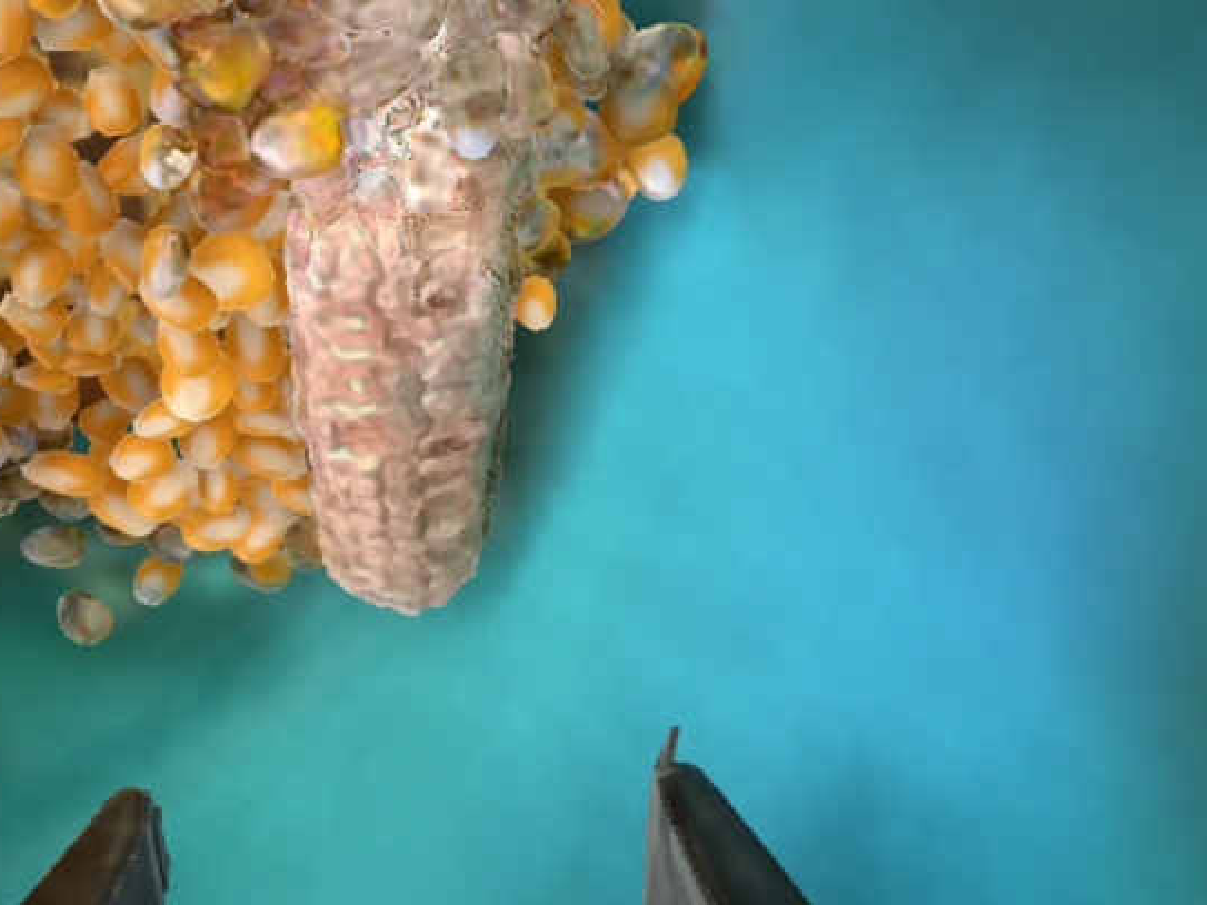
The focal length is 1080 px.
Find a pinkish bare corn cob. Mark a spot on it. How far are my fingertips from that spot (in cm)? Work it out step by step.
Where the fingertips would meet: at (408, 820), depth ≈ 10.0 cm
Pinkish bare corn cob: at (385, 454), depth ≈ 14.9 cm
Forward = object depth - fingertip depth = 14.9 - 10.0 = 4.9 cm
Right of the fingertips ≈ -0.6 cm
Down from the fingertips ≈ -3.3 cm
Total distance = sqrt(forward^2 + right^2 + down^2) = sqrt(4.9^2 + (-0.6)^2 + (-3.3)^2) = 5.9 cm
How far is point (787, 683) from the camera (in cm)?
13.9
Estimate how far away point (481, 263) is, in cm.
13.8
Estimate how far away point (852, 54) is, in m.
0.136
